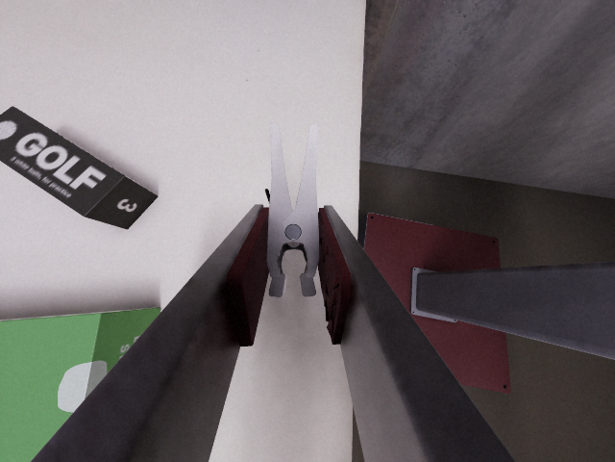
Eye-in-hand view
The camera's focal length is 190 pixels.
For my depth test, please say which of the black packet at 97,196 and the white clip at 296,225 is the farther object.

The black packet.

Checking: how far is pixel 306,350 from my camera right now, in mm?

157 mm.

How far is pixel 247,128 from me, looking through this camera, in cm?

21.1 cm.

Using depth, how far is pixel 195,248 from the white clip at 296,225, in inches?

5.8 in.

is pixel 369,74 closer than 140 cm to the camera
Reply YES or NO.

YES.

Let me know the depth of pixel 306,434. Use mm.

142 mm.

